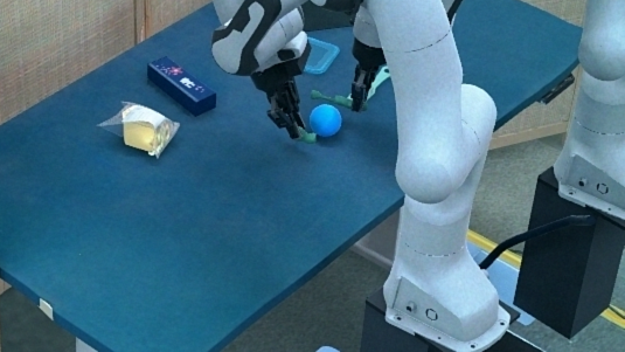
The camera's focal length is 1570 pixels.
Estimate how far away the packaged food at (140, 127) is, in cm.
298.3
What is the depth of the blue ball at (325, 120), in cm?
309.1
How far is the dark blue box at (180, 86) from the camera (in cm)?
309.1
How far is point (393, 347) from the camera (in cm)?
271.1
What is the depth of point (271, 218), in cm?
286.0
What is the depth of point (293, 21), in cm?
277.6
